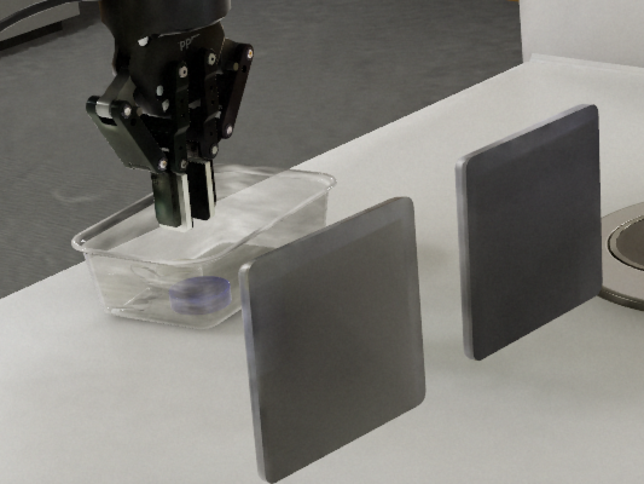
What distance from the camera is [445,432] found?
3.778 ft

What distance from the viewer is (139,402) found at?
122.7 cm

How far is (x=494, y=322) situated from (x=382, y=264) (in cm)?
8.2

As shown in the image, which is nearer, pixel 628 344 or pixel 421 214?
pixel 628 344

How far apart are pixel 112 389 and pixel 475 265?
1.550ft

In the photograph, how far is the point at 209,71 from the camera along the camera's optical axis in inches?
47.97

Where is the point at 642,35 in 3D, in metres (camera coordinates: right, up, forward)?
(0.265, 0.170, 1.733)

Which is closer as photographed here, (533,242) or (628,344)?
(533,242)

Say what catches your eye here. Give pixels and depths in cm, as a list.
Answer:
- round metal fixture (638, 242): 137.6 cm

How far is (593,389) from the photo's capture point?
46.67 inches

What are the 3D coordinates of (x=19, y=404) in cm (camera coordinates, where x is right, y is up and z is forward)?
(-17.9, -9.6, 124.0)

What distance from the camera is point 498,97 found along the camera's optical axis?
5.656ft

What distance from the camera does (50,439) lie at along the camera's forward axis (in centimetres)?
119.1

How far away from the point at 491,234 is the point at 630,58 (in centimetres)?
95.5

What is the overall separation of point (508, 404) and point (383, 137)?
0.511m

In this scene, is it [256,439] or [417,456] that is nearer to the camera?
[256,439]

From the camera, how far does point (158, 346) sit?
4.273ft

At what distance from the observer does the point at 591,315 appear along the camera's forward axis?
128.4 cm
